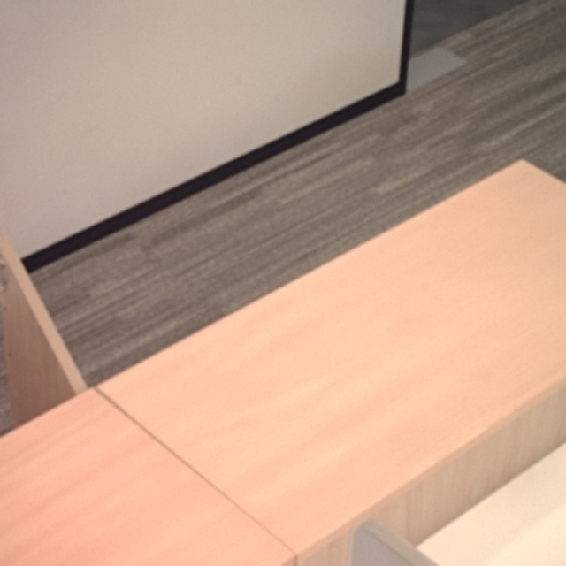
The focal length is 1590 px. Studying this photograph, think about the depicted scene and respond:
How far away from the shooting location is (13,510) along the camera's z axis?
2.01m

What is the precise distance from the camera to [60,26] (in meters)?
3.53

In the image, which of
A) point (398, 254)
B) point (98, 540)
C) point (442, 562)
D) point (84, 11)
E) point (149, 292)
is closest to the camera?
point (98, 540)

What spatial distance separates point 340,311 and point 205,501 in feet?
1.42

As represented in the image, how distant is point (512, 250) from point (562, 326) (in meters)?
0.19

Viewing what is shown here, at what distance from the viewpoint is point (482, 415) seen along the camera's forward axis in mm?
2174

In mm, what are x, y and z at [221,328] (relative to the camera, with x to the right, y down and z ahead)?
(-89, 66, 2304)

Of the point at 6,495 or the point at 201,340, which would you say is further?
the point at 201,340

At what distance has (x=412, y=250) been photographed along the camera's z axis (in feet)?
8.10

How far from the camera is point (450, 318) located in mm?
2337

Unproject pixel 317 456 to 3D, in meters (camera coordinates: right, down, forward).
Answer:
(0.046, 0.229, 2.100)

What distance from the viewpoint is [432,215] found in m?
2.54

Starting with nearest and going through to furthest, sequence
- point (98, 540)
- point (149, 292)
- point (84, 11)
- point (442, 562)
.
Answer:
point (98, 540), point (442, 562), point (84, 11), point (149, 292)

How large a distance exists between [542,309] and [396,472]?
0.42 meters

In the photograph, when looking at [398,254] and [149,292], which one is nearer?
[398,254]

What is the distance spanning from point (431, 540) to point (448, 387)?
212 millimetres

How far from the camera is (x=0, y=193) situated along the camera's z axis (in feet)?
11.97

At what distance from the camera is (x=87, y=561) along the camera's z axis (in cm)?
194.4

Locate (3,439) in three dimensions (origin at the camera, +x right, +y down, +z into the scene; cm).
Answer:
(-37.1, 20.7, 210.9)

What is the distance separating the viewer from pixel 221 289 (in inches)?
149.93

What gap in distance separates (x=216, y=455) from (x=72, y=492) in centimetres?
19.6

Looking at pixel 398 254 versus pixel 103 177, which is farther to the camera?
pixel 103 177

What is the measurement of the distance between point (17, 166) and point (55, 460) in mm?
1671
